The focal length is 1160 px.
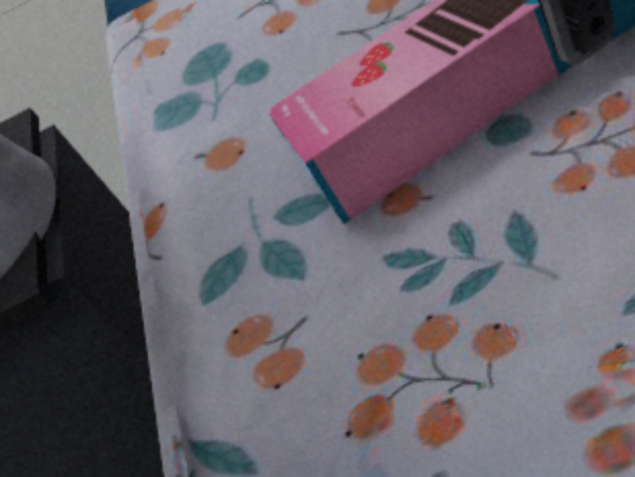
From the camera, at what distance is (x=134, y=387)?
0.706 meters

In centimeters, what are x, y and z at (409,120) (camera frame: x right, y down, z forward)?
(4.4, -5.5, 54.5)

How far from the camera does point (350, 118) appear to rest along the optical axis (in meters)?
0.542

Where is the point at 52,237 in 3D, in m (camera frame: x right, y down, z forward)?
(-0.144, 0.000, 0.667)

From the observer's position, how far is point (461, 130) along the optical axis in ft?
1.838

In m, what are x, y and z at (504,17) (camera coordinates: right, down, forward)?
(0.088, -0.104, 0.541)

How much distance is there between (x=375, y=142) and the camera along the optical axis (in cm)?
54.4

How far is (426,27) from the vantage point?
1.842 feet

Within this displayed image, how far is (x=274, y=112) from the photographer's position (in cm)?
57.0

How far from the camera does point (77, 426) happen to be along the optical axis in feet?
2.354

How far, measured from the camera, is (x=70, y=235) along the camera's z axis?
678 millimetres

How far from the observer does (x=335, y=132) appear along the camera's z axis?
1.770 feet
